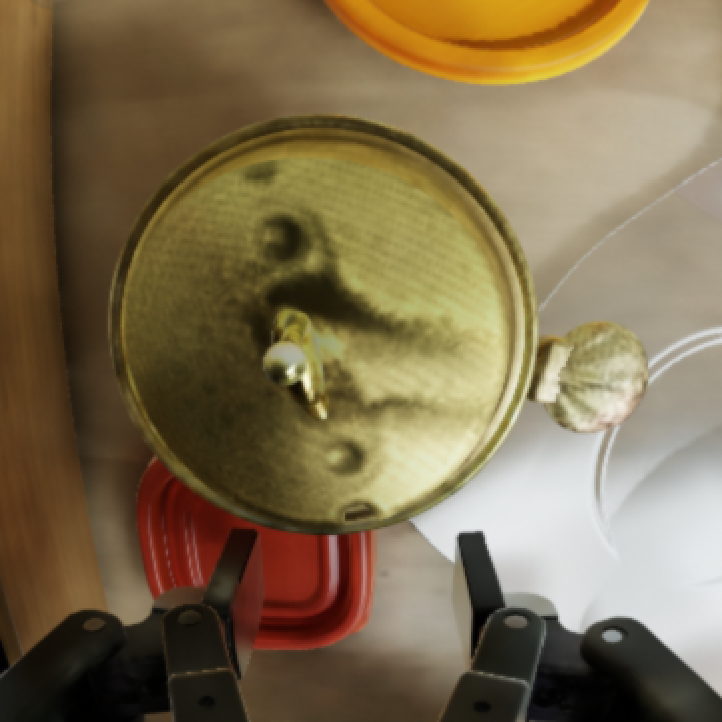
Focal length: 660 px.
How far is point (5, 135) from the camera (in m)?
0.14
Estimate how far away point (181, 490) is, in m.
0.18
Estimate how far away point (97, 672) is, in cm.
11.3
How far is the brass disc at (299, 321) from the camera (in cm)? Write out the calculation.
Physical size ≈ 5.9 cm
Opposite edges: (180, 202), (453, 475)
Size in the image = √((453 − 180)² + (475 − 202)²) = 386 px
Distance from the camera = focal length × physical size ÷ size in the image = 660 × 5.9 ÷ 386 = 10.1 cm
